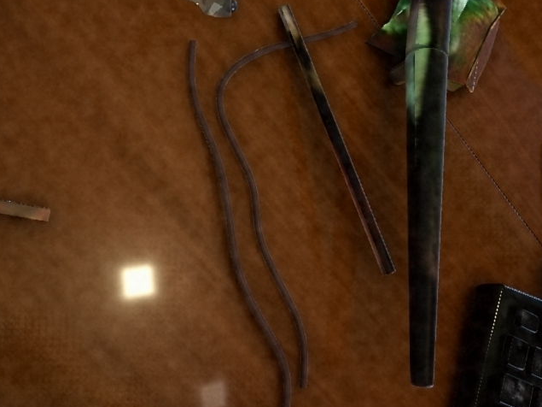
If you measured straight from pixel 40,61 to pixel 403,75 with a ruler, what would you get? No need to be exact.
Somewhere around 18 centimetres.
Between pixel 105,11 and pixel 485,290, what's closest to the camera?
Closer: pixel 105,11
Between pixel 40,61 and pixel 403,75, what's closest to the camera?
Going with pixel 40,61.
Checking: how far is pixel 498,115 from pixel 105,11? No need to be exact.
Somewhere around 24 centimetres.
Estimate how far from the lens pixel 277,66 is. No need to be exact.
That's 27 centimetres.
